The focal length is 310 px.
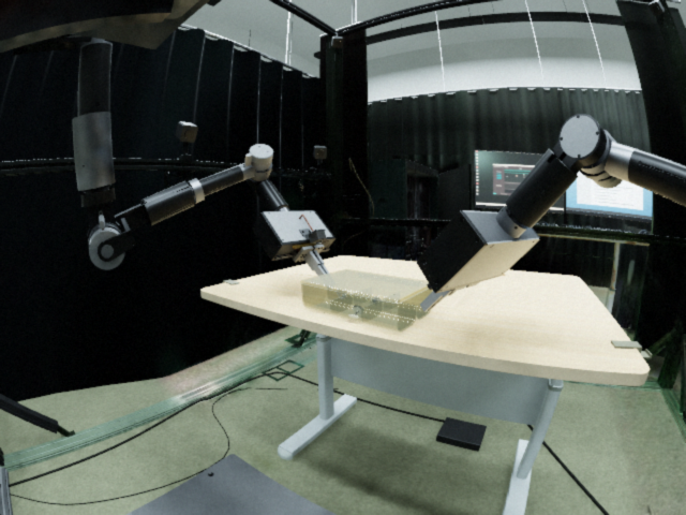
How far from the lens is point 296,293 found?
0.61 metres

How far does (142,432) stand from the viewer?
2.742 ft

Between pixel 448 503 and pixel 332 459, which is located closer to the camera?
pixel 448 503

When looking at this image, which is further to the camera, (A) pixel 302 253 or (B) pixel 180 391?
(B) pixel 180 391

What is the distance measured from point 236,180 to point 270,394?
0.99 m

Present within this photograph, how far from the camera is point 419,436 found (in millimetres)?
946

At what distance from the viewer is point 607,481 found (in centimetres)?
51.7

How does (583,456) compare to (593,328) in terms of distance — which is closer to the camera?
(593,328)

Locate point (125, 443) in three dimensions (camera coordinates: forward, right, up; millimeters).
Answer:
(764, -777, -666)

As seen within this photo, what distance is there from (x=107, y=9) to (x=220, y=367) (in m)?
1.59

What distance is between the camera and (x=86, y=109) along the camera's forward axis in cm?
30.4

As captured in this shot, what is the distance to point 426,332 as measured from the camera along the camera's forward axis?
1.320 ft

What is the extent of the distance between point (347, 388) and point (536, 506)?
3.020ft

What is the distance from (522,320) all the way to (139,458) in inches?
45.61

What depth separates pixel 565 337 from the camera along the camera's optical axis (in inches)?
13.34

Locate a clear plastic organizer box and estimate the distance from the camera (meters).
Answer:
(376, 305), 0.405 meters

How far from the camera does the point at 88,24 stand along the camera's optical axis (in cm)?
8.3

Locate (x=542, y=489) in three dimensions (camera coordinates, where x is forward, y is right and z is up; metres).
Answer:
(0.589, 0.593, -0.689)
